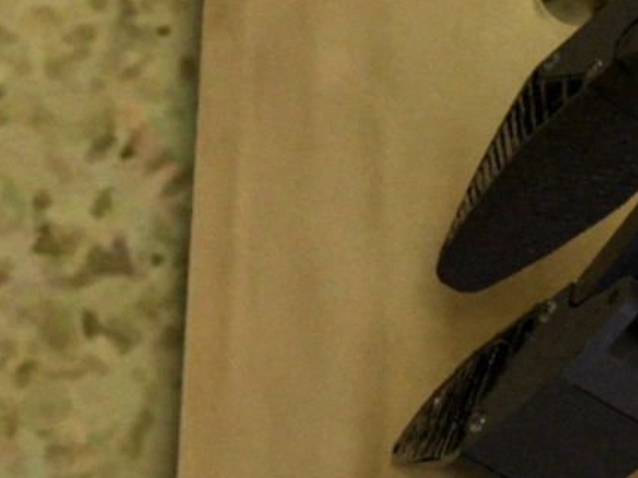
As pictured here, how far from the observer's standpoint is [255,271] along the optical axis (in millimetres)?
519

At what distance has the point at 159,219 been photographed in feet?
1.778

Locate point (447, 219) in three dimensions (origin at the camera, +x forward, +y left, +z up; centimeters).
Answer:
(52.1, -3.1, 0.5)

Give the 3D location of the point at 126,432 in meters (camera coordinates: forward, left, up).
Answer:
(0.527, 0.046, -0.046)

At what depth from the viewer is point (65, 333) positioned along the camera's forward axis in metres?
0.534

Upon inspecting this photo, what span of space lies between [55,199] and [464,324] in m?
0.109

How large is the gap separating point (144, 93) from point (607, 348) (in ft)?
0.658

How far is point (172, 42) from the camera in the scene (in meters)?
0.555

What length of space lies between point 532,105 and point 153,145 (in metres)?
0.118

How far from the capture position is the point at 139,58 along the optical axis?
55.5 centimetres

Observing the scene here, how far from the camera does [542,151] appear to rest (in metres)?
0.460

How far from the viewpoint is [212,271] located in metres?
0.520

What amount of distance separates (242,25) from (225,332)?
7.8 centimetres

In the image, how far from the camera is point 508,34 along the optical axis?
53.4 cm

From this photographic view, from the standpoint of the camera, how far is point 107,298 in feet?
1.760

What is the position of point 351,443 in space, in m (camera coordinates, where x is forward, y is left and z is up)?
(0.506, -0.008, -0.047)
